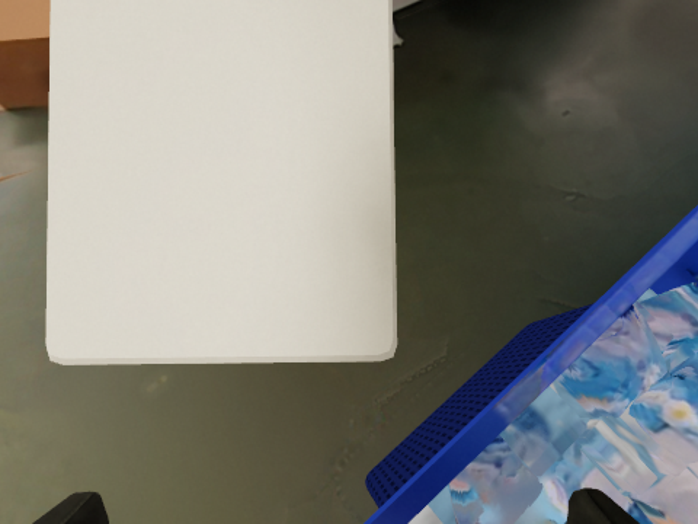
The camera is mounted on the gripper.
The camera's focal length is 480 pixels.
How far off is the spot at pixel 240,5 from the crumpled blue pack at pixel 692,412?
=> 68.2 cm.
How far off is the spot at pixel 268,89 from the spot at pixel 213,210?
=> 3.2 cm.
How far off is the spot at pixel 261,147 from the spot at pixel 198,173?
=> 1.6 cm.
